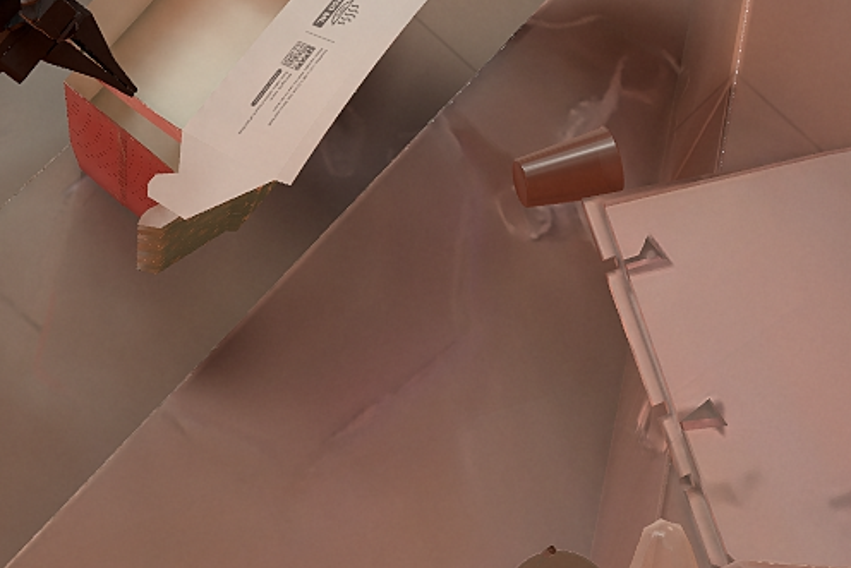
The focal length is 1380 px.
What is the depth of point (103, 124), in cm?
112.4
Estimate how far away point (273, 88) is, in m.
1.013
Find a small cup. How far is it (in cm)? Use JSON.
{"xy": [579, 160], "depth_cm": 119.0}
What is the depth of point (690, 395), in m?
1.045
